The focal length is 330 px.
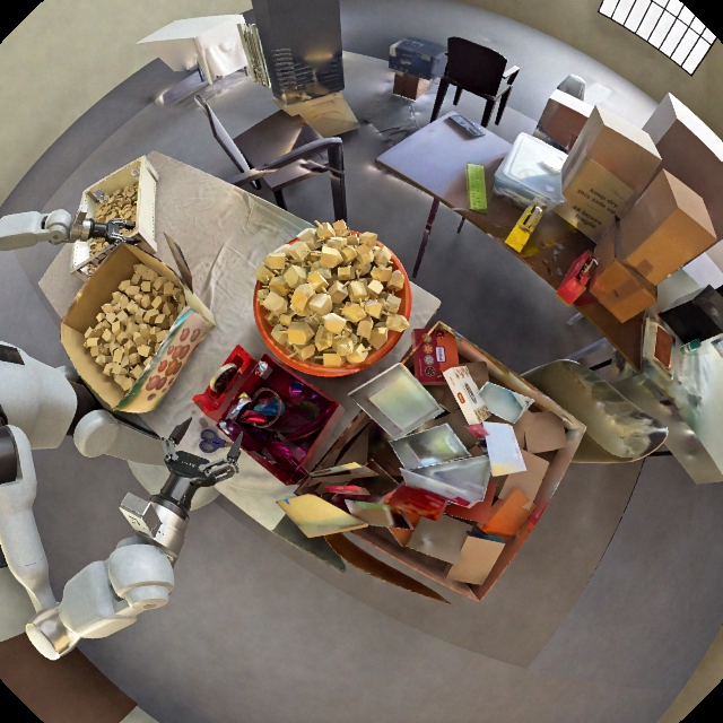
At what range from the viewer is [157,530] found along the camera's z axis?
1.121 feet

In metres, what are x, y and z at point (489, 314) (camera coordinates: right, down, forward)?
(0.718, -0.263, 1.752)

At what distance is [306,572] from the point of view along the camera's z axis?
1396 millimetres

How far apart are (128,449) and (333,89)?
6.744ft

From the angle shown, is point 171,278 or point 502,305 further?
point 502,305

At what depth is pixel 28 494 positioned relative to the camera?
325 mm

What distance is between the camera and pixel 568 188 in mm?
944

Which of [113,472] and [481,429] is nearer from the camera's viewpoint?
[481,429]

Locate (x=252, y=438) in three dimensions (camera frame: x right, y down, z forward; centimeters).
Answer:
(-24.9, 17.7, 71.7)

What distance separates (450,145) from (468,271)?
2.659 ft

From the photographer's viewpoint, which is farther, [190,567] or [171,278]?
[190,567]

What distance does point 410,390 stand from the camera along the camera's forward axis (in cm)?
72.4

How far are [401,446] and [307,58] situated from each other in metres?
1.887

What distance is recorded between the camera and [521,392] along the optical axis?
830 mm

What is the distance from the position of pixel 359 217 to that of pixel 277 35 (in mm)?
1201

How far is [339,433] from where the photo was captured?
83.2cm

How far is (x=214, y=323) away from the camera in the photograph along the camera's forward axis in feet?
2.929
